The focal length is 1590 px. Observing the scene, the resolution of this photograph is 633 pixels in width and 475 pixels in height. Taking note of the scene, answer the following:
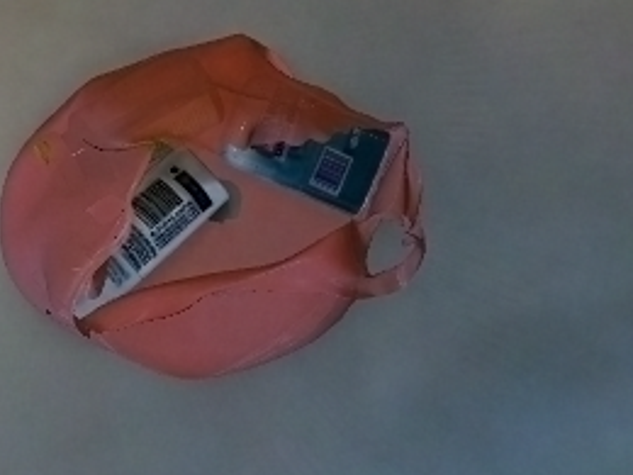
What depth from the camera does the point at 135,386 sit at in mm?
991

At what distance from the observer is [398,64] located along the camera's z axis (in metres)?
1.034

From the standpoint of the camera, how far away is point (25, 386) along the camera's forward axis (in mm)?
976

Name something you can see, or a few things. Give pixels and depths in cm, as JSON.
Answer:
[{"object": "red plastic bag", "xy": [166, 325], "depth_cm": 96.2}]

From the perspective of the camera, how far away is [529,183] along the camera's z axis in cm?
105.3

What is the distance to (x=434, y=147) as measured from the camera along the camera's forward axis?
3.408 feet

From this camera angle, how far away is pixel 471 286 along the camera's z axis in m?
1.042

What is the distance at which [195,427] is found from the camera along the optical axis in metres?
0.998

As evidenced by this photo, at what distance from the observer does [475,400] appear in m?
1.041
